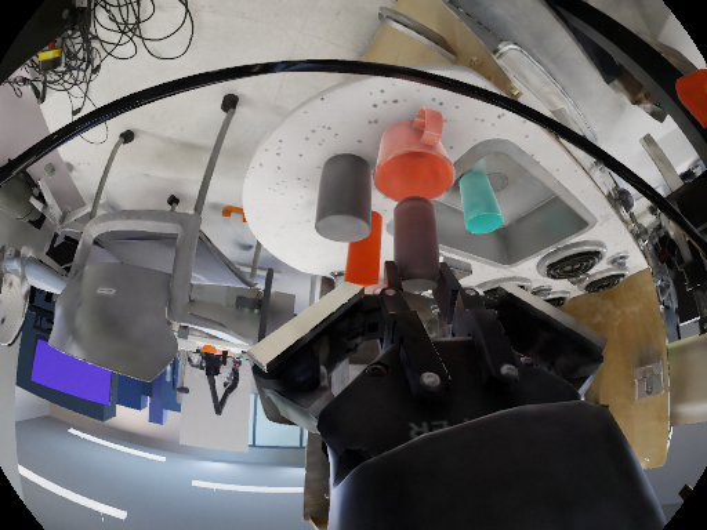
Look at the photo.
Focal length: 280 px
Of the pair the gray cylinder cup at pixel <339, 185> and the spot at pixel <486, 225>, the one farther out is the spot at pixel <486, 225>.
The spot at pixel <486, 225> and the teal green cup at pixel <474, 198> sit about 0.047 m from each other.
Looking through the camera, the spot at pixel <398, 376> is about 0.078 m away.
